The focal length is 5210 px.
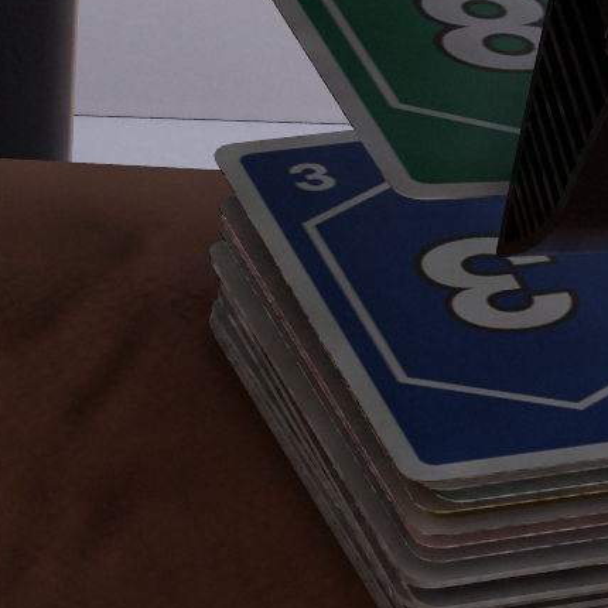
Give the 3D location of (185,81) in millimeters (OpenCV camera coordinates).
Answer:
(-49, -93, 2166)

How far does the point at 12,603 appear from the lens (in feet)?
2.170

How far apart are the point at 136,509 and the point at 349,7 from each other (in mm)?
76

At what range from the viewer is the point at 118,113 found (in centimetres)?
213.9

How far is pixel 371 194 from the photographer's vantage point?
69.5cm

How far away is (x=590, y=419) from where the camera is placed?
0.652m

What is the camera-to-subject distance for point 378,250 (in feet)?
2.241

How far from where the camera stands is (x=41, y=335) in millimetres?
715

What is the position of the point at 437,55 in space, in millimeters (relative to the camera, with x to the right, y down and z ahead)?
(16, -31, 643)

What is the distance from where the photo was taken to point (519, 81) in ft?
2.099

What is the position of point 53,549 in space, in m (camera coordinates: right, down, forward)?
(-0.032, 0.032, 0.672)

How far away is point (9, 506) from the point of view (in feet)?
2.230

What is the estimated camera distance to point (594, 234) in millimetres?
605
